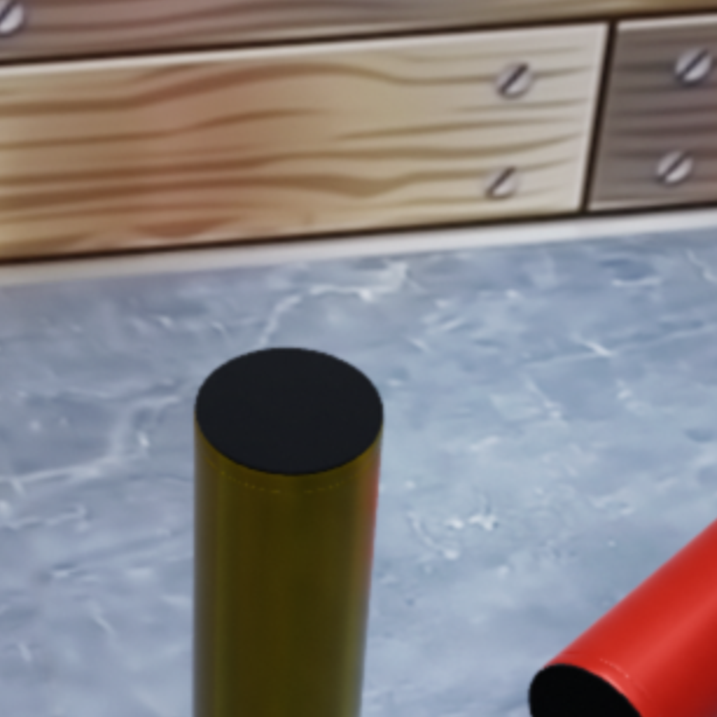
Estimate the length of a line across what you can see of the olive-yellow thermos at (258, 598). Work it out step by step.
Actual size ≈ 6.5 cm
Edges: (192, 598), (368, 600)
Size in pixels = √((368 - 192)² + (600 - 598)²) = 176 px
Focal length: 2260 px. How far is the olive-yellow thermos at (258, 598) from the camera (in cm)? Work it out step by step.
Depth = focal length × actual size / size in pixels = 2260 × 6.5 / 176 = 83.5 cm
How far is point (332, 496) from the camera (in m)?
0.767
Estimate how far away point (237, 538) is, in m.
0.782
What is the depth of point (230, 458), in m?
0.762
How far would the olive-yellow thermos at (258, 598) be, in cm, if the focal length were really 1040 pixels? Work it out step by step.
Depth = focal length × actual size / size in pixels = 1040 × 6.5 / 176 = 38.4 cm
